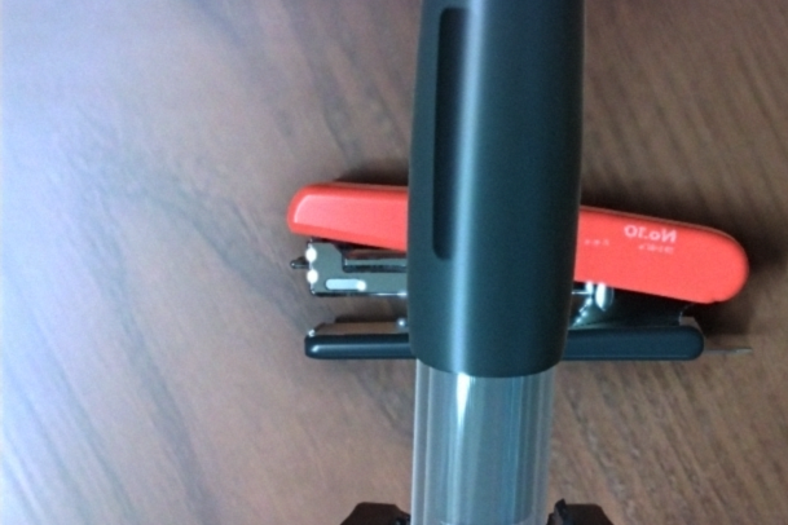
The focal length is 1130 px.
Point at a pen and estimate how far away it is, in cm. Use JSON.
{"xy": [506, 310], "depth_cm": 7.4}
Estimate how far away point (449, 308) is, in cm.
7.4
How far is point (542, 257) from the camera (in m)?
0.07
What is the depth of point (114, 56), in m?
0.27
